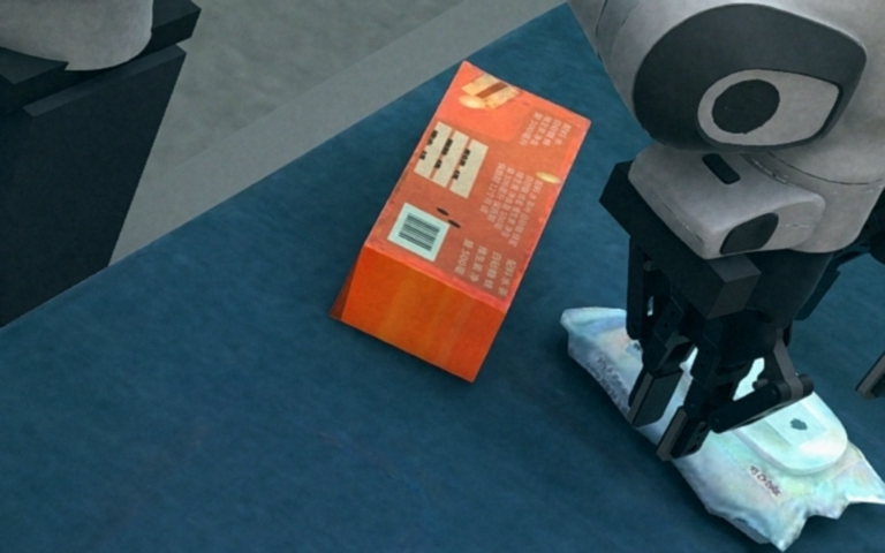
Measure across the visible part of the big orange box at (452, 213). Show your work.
Physical size ≈ 8.6 cm
Edge pixels: (395, 186), (532, 252)
Size in the image = √((532 − 395)² + (252 − 186)²) = 152 px
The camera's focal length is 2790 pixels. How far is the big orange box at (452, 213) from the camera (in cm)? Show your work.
Depth = focal length × physical size / size in the image = 2790 × 8.6 / 152 = 157.9 cm
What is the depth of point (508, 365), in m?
1.58
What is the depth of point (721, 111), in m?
1.28
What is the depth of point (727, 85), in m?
1.27
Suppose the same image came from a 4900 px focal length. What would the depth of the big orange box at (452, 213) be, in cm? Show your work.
Depth = focal length × physical size / size in the image = 4900 × 8.6 / 152 = 277.2 cm
